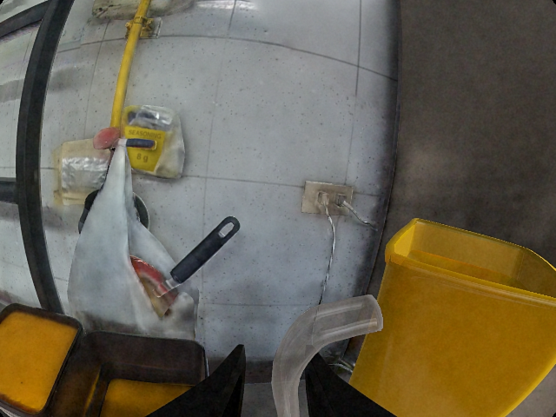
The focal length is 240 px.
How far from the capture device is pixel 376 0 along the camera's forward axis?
42.1 cm

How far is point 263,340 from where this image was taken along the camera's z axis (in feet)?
1.92

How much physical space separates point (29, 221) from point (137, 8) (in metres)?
0.46

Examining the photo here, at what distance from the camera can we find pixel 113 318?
35.9cm

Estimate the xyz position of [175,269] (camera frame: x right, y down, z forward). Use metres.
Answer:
(-0.172, 0.103, 0.366)

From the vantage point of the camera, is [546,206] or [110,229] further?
[110,229]

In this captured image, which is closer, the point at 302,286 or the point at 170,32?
the point at 170,32

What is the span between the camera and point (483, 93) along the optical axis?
0.21m

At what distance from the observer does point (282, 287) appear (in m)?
0.55

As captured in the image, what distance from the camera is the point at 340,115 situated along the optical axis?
18.97 inches

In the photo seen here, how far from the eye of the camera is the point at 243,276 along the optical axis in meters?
0.53

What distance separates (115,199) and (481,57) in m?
0.63

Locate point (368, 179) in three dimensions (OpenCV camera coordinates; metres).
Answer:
(0.214, -0.069, 0.529)

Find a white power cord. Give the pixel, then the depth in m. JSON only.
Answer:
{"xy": [321, 196], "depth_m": 0.485}

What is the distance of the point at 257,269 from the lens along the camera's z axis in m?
0.53

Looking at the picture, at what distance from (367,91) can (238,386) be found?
57.5cm

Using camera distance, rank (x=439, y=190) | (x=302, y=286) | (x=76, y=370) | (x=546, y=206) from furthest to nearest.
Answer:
(x=302, y=286) > (x=439, y=190) > (x=76, y=370) > (x=546, y=206)

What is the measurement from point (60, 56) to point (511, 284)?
32.91 inches

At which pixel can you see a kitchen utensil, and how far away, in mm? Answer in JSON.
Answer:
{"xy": [181, 273], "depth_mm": 366}
